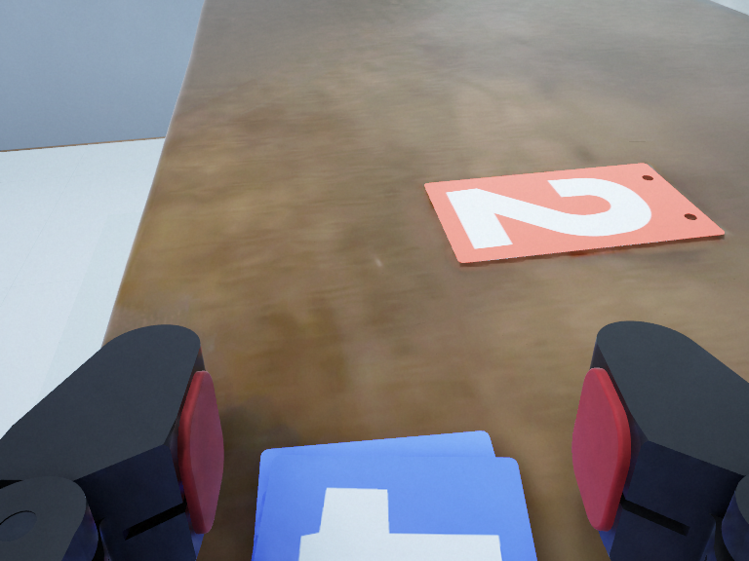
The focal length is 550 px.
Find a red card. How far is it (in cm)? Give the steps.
Location: (590, 197)
Edges: (440, 223), (688, 200)
Span in the image = sqrt((688 - 440)^2 + (223 - 200)^2) = 249 px
Real span ≈ 14.0 cm
Depth = focal length * real span / span in the image = 550 * 14.0 / 249 = 30.9 cm
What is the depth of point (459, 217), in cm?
29.7
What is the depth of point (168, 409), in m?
0.120
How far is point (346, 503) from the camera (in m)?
0.167
